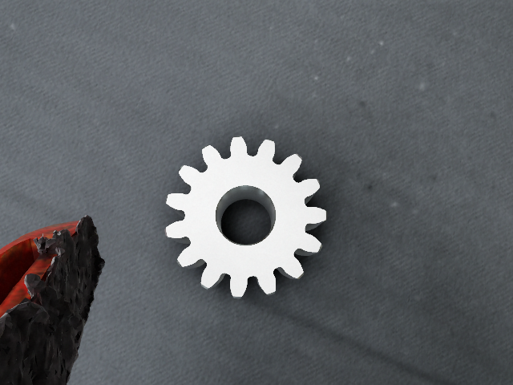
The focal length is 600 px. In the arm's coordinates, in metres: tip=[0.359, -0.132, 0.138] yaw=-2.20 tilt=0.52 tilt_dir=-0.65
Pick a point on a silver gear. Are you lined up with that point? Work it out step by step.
Silver gear: pixel (261, 171)
Spot straight below the gripper: (291, 271)
Gap right in the picture ≈ -0.007 m
Gap up in the picture ≈ 0.026 m
Picture right, in the arm's axes = (cos(yaw), sin(yaw)) = (cos(-2.20), sin(-2.20)) = (-0.589, -0.808)
Picture up, in the arm's axes = (-sin(yaw), cos(yaw)) = (0.808, -0.589)
Move = gap right · picture right + gap up · picture up = -0.007 · (-0.589, -0.808) + 0.026 · (0.808, -0.589) = (0.025, -0.010) m
New position = tip + move = (0.359, -0.132) + (0.025, -0.010) = (0.384, -0.142) m
Length of the move = √(0.025² + (-0.010)²) = 0.027 m
Lined up (within 0.02 m)? 0.027 ≥ 0.02, so no
